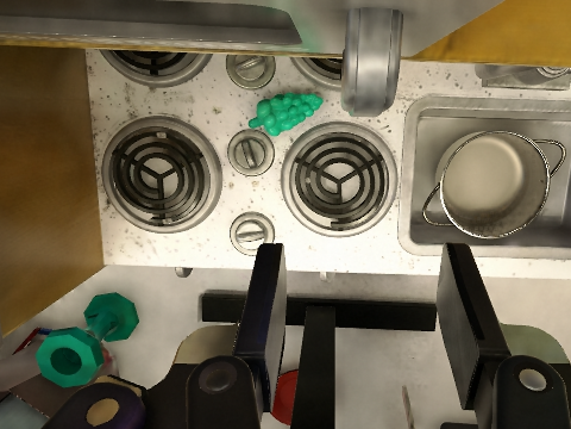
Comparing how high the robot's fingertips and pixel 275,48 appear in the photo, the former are lower.
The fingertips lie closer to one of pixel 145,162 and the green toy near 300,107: the green toy near 300,107.
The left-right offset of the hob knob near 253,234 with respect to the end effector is 10.4 centimetres to the left.
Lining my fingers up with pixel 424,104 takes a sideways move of 8.8 centimetres to the right.
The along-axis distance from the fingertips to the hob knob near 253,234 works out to 31.8 centimetres.
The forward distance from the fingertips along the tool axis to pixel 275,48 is 15.1 centimetres.
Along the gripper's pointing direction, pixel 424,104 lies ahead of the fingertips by 38.5 centimetres.
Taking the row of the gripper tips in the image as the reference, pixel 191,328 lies below it.
